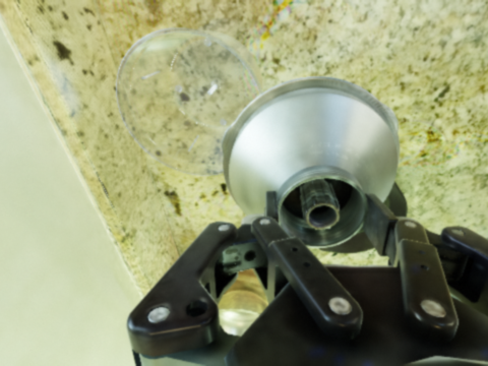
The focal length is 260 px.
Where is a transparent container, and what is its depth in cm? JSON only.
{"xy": [172, 115], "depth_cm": 31.9}
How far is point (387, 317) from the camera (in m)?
0.075
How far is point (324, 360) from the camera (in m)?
0.062
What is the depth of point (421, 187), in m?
0.405
